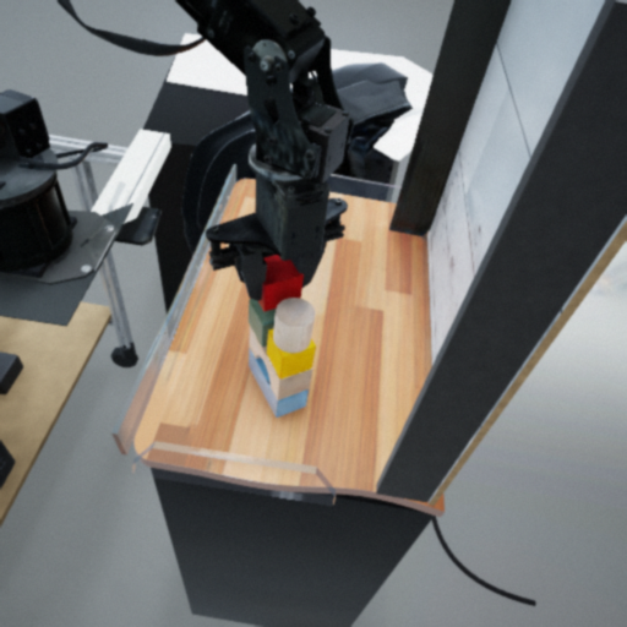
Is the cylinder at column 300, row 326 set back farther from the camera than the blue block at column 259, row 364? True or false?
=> false
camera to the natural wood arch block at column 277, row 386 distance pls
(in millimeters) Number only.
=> 413
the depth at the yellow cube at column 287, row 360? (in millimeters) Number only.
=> 387
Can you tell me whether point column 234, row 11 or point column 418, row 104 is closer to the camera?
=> point column 234, row 11
